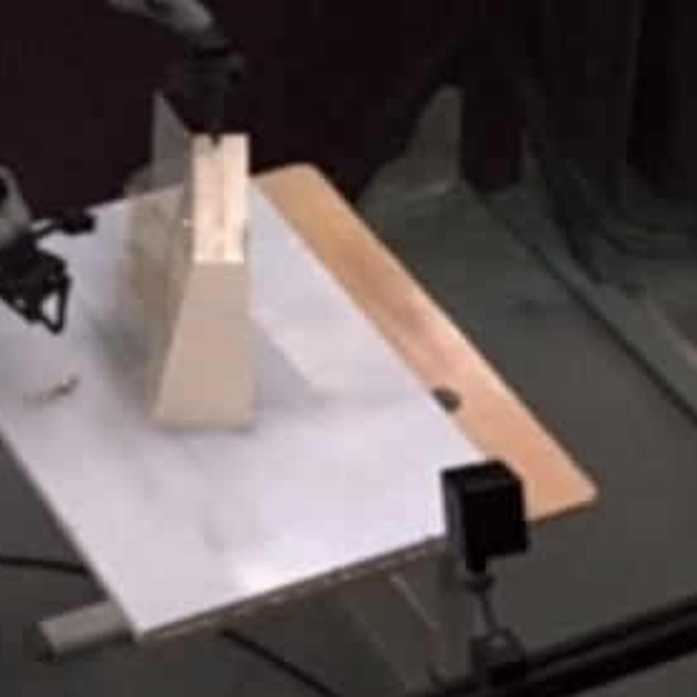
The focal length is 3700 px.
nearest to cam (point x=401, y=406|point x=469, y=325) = Point x=401, y=406
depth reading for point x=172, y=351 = 14.5 ft
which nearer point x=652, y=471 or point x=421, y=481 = Point x=421, y=481
